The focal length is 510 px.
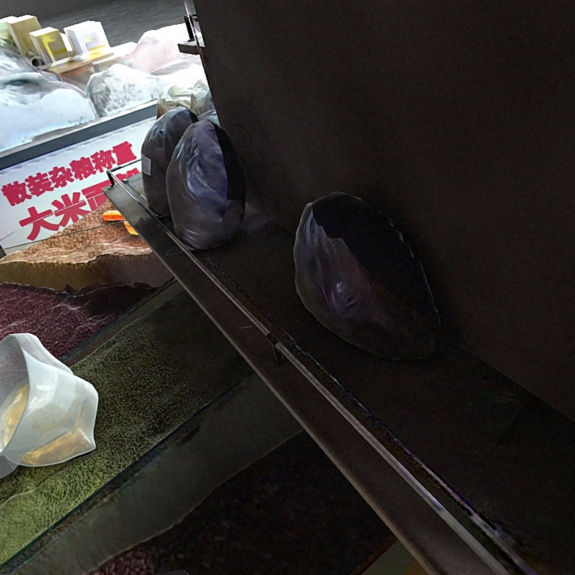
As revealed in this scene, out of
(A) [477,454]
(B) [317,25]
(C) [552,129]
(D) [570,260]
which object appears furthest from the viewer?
(B) [317,25]

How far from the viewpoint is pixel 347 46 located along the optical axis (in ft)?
1.60

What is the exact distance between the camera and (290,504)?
0.73m

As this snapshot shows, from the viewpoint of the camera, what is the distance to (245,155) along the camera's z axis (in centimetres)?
82.8

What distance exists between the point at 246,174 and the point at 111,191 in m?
0.41

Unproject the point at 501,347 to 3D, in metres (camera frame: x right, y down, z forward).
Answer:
(0.206, 0.057, 0.491)

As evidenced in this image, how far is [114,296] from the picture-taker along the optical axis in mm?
1290

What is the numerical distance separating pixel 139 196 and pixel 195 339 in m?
0.39

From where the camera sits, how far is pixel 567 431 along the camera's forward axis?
1.458 feet

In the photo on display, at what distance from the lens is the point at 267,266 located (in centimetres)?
74.9

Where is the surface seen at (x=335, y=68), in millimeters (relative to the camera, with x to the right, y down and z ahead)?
(49, -224, 519)

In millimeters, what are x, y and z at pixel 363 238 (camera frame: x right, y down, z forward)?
(77, -50, 517)

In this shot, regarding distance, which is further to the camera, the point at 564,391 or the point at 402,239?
the point at 402,239

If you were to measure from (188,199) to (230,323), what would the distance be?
21.8cm

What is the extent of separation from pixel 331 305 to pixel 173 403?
0.32m

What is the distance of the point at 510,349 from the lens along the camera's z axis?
0.48 m

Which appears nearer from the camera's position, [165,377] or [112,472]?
[112,472]

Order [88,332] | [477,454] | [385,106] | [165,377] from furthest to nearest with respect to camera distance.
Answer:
[88,332] → [165,377] → [385,106] → [477,454]

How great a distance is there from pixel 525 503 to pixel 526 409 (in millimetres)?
94

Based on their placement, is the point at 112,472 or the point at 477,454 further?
the point at 112,472

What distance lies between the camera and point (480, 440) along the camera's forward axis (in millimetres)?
455

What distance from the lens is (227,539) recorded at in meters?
0.71

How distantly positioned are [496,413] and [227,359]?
41.0 centimetres
